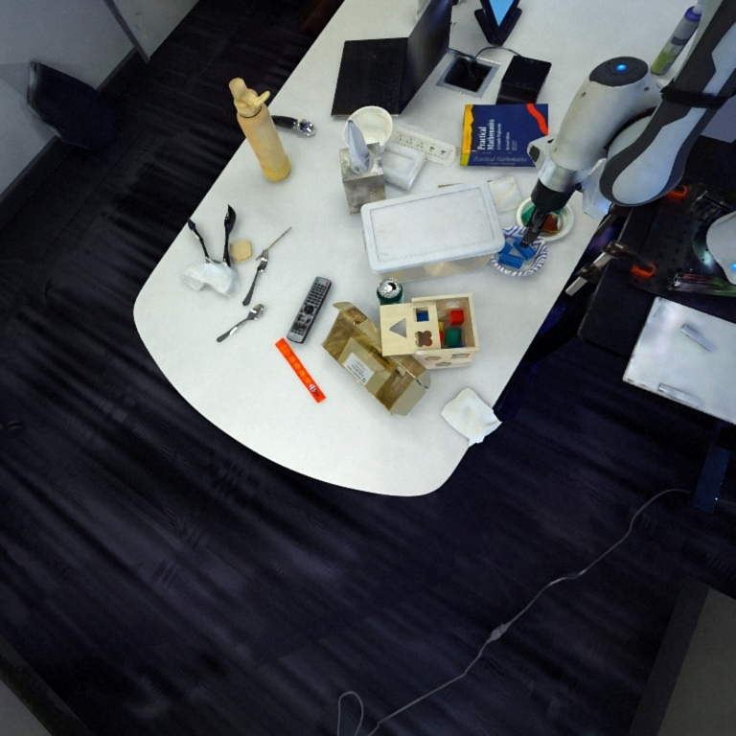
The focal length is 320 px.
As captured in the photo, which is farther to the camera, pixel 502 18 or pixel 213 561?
pixel 213 561

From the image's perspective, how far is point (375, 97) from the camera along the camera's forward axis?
3.554 feet

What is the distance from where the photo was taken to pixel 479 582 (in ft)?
4.483

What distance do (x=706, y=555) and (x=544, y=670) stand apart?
0.794 m

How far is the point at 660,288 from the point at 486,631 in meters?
1.400

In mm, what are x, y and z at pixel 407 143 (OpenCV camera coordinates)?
(127, -719, 1038)

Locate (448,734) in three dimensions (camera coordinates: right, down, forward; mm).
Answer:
(309, 1416, 1254)

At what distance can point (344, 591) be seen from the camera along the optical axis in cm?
141.4

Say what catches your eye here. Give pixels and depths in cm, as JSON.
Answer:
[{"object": "laptop", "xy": [368, 80], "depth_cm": 110.7}, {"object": "wooden box", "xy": [437, 358], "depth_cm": 77.1}, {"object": "tissue box", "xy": [355, 169], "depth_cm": 88.0}, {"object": "container", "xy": [469, 215], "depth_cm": 81.0}, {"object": "white board", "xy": [694, 356], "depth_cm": 63.8}, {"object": "blue book", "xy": [522, 124], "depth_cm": 95.3}]

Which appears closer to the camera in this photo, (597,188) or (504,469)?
(597,188)

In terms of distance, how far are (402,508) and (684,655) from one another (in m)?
1.087

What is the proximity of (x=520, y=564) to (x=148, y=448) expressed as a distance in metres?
1.851

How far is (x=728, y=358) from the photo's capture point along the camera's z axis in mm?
630

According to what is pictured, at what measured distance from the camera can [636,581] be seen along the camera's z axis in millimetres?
1306

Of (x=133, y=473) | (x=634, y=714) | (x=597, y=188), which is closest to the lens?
(x=597, y=188)

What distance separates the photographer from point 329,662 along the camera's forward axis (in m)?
1.356

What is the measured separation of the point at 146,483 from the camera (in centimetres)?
163.3

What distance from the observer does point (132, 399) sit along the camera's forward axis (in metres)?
1.756
